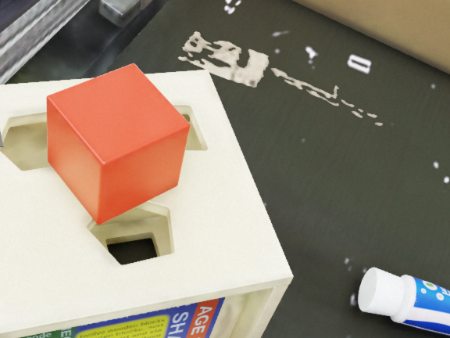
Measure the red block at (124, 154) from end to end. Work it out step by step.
True span ~ 6.2 cm
Endpoints: (87, 80), (148, 201)
Span in pixels = sqrt((148 - 87)**2 + (201 - 80)**2) = 136 px
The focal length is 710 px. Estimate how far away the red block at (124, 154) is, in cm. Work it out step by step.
Depth = focal length * true span / span in pixels = 710 * 6.2 / 136 = 32.4 cm
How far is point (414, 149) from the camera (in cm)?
60.9
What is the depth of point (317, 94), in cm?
62.4
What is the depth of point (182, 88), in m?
0.393
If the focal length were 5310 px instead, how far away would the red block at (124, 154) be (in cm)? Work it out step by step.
Depth = focal length * true span / span in pixels = 5310 * 6.2 / 136 = 242.1 cm
